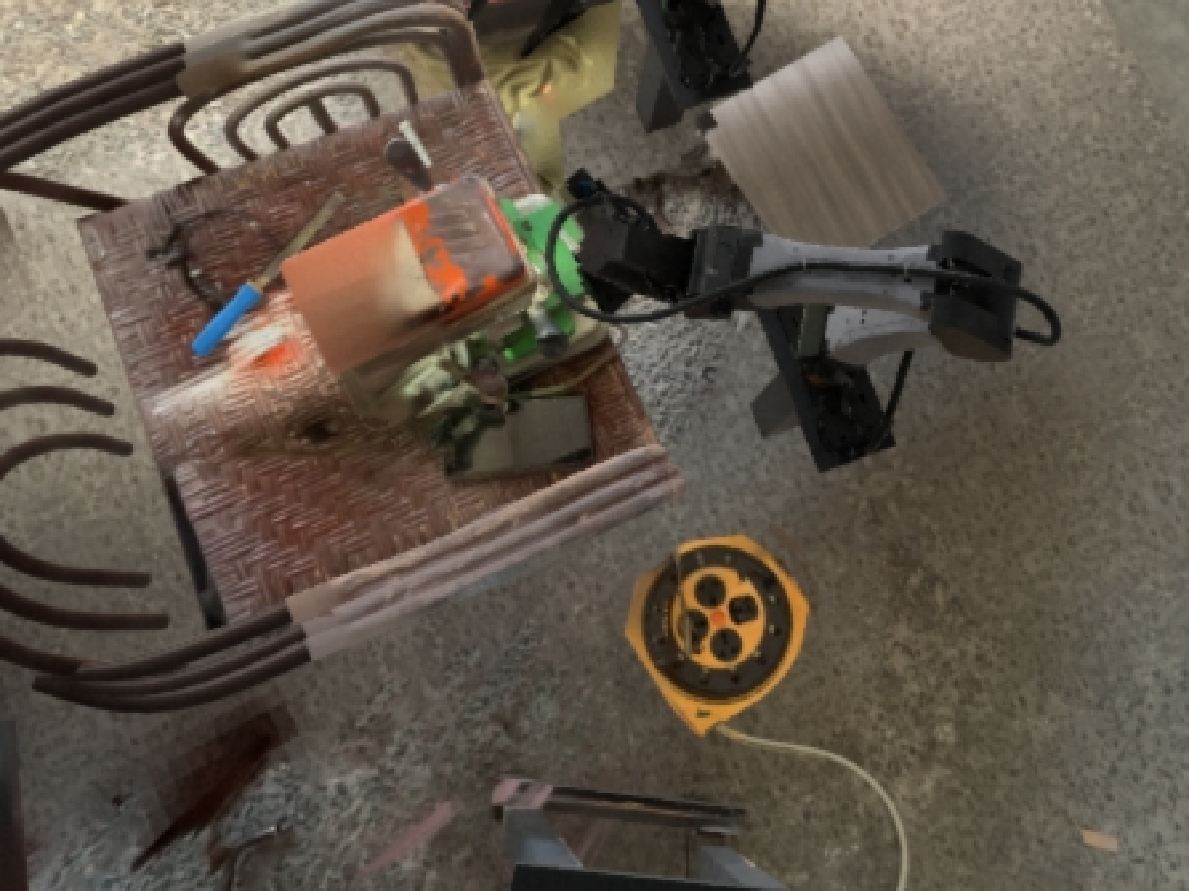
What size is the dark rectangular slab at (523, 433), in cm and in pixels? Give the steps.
Real size: about 15.8 cm
Opposite edges: (452, 441), (593, 427)
Apparent size = sqrt((593 - 452)^2 + (441 - 427)^2) = 142 px
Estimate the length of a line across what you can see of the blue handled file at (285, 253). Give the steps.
Real size: about 23.8 cm
Opposite edges: (197, 352), (338, 194)
Apparent size = sqrt((338 - 197)^2 + (352 - 194)^2) = 212 px
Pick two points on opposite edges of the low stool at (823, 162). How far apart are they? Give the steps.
Real size: about 26.3 cm
Opposite edges: (766, 77), (876, 241)
Apparent size = sqrt((876 - 766)^2 + (241 - 77)^2) = 197 px
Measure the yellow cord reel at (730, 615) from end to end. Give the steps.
Real size: about 26.0 cm
Opposite edges: (649, 670), (810, 562)
Apparent size = sqrt((810 - 649)^2 + (670 - 562)^2) = 194 px
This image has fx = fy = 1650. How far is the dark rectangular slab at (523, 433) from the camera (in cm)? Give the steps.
Distance = focal length * real size / apparent size = 1650 * 15.8 / 142 = 183.6 cm
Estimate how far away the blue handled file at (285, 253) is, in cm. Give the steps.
Distance = focal length * real size / apparent size = 1650 * 23.8 / 212 = 185.2 cm
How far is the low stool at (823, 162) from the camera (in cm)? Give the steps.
Distance = focal length * real size / apparent size = 1650 * 26.3 / 197 = 220.3 cm
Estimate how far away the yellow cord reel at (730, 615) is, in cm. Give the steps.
Distance = focal length * real size / apparent size = 1650 * 26.0 / 194 = 221.1 cm
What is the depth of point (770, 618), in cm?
211.9
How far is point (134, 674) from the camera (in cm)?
149.0
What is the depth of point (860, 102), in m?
2.19
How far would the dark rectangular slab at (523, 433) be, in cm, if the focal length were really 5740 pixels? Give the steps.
Distance = focal length * real size / apparent size = 5740 * 15.8 / 142 = 638.7 cm
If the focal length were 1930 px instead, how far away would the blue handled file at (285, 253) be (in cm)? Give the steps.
Distance = focal length * real size / apparent size = 1930 * 23.8 / 212 = 216.7 cm
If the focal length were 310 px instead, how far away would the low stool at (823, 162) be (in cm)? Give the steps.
Distance = focal length * real size / apparent size = 310 * 26.3 / 197 = 41.4 cm
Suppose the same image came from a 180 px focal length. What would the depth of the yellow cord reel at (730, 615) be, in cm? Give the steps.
Distance = focal length * real size / apparent size = 180 * 26.0 / 194 = 24.1 cm
